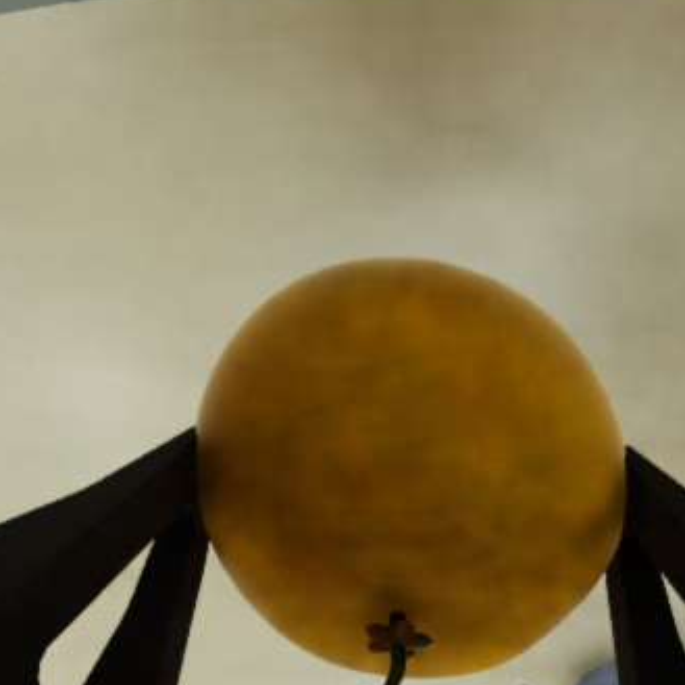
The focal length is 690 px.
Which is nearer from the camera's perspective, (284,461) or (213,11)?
(284,461)

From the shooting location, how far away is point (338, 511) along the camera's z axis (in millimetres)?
90

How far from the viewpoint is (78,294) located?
25.4 centimetres

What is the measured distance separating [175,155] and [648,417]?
19.9cm

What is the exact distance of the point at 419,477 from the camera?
8.7 centimetres

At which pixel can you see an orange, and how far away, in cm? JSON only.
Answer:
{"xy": [382, 419], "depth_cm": 8.9}

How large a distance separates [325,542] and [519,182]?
15.0 cm

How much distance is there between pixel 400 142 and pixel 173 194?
8.0cm

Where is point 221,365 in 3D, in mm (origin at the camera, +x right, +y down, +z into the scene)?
(-20, 4, 111)

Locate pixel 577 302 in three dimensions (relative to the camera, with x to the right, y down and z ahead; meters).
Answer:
(0.081, -0.013, 0.226)

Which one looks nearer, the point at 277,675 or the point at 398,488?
the point at 398,488

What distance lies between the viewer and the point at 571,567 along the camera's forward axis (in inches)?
3.57

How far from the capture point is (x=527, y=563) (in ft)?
0.292

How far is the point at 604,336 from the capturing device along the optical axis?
23.1 cm

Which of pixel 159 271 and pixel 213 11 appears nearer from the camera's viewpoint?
pixel 213 11

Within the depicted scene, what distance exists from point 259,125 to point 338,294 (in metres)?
0.126

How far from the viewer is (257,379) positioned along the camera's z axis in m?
0.100

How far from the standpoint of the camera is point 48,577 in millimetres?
67
